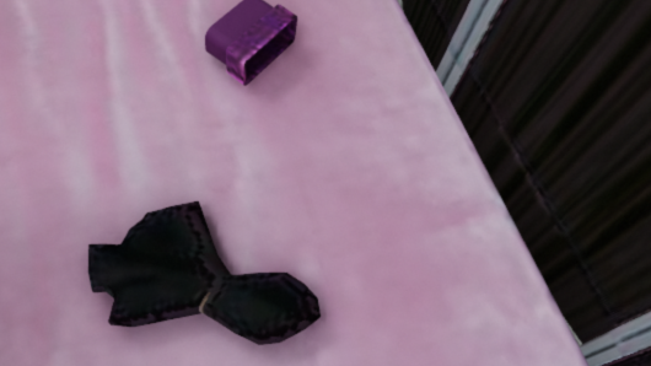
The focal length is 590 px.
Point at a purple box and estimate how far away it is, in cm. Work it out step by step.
Pixel: (243, 27)
Opposite edges: (221, 62), (282, 6)
Apparent size = √((282 − 221)² + (62 − 6)²) = 83 px
Actual size ≈ 6.7 cm
Distance from the camera = focal length × actual size / apparent size = 590 × 6.7 / 83 = 47.6 cm
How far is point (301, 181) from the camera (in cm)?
44.8
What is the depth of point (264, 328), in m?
0.367
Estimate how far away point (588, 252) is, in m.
1.046
